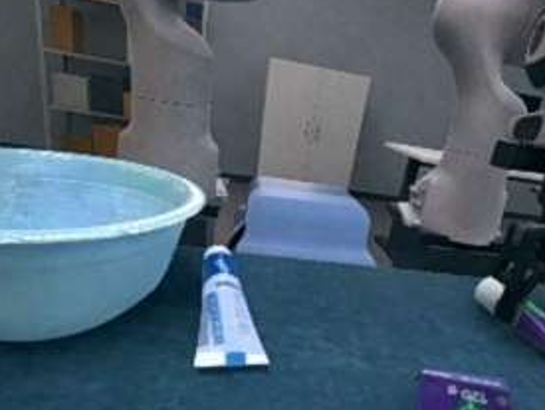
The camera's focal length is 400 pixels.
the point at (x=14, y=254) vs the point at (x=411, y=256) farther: The point at (x=411, y=256)
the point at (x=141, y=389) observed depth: 0.254 meters
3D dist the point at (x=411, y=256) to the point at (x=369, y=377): 0.451 meters
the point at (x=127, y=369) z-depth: 0.272 meters
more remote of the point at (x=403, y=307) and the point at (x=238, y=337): The point at (x=403, y=307)
